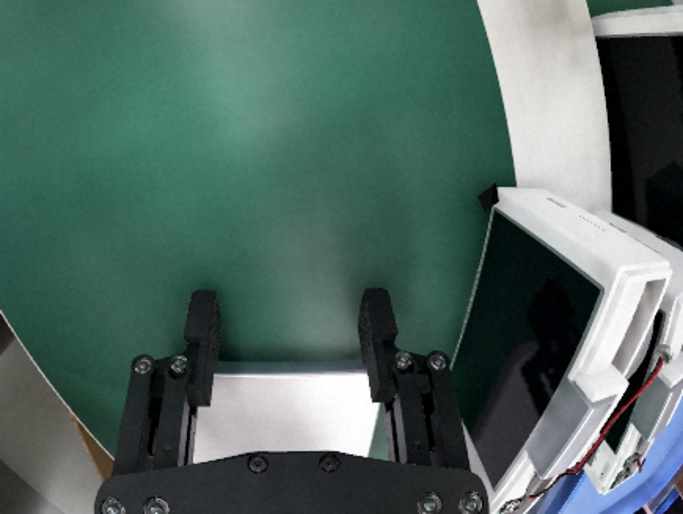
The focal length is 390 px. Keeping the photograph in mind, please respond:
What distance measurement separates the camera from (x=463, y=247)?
12.8 cm

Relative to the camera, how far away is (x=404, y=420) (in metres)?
0.094

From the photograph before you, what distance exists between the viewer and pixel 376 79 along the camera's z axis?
0.100 metres

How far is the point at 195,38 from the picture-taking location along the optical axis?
0.087 meters

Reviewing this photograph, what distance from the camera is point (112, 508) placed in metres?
0.062

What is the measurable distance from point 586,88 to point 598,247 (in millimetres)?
73

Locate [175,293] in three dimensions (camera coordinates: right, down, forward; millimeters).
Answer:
(-54, 13, 118)

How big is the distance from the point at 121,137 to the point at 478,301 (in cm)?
12.5

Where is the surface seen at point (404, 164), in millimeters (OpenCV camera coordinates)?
(19, -27, 112)

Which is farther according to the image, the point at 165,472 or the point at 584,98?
the point at 584,98

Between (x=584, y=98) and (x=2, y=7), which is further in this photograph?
(x=584, y=98)

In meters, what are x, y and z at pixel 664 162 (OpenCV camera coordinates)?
(0.116, -0.028, 0.101)

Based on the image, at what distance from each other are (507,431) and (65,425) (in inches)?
62.92

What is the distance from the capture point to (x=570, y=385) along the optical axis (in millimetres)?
79

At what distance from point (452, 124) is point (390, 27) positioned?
34 mm

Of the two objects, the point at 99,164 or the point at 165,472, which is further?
the point at 99,164

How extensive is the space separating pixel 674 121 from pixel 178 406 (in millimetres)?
171

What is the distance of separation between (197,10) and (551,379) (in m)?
0.134

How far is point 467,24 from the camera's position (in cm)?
9.7

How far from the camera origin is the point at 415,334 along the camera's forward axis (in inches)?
5.52

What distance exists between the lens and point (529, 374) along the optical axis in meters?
0.096
